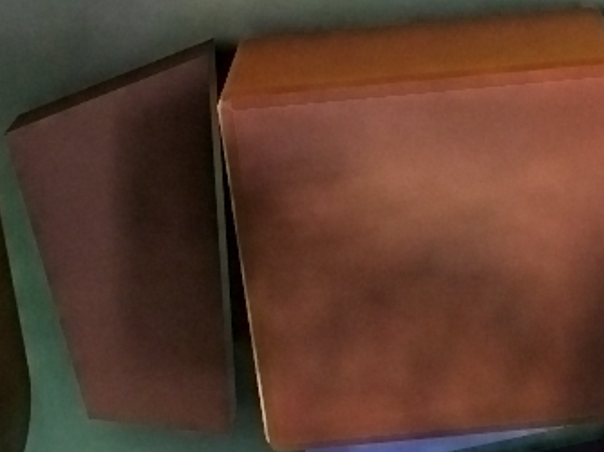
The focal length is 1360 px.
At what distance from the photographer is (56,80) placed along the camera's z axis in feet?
0.319

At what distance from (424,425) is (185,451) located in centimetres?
2.5

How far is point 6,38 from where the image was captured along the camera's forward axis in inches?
3.79

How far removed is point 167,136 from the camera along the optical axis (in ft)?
0.308

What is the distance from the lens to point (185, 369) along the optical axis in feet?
0.332

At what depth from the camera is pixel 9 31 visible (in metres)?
0.096

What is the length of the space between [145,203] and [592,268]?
0.103ft

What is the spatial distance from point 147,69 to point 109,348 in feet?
0.068

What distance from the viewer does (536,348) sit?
0.088 meters

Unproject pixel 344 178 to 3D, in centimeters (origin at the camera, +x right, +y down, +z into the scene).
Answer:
(0.3, -0.3, 8.4)

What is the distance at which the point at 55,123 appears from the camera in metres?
0.094

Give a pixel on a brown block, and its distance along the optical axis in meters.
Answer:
(158,149), 0.094 meters

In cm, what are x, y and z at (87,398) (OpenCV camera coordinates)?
(-1.6, 1.3, 10.3)

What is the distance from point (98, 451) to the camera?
0.109 m
